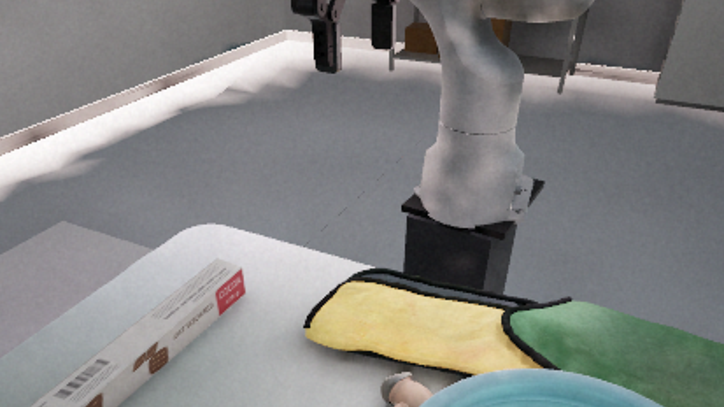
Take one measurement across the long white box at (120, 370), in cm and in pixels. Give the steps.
Actual size ≈ 5.4 cm
Edges: (101, 349), (136, 389)
Size in pixels = √((136 - 101)² + (389 - 349)²) = 53 px
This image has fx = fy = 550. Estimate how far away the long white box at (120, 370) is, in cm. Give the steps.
Distance = focal length · actual size / size in pixels = 550 · 5.4 / 53 = 56.0 cm
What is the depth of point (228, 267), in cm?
67.7
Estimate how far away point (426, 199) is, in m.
0.870
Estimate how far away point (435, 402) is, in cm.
43.4
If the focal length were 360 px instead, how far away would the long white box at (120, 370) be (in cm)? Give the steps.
Distance = focal length · actual size / size in pixels = 360 · 5.4 / 53 = 36.7 cm
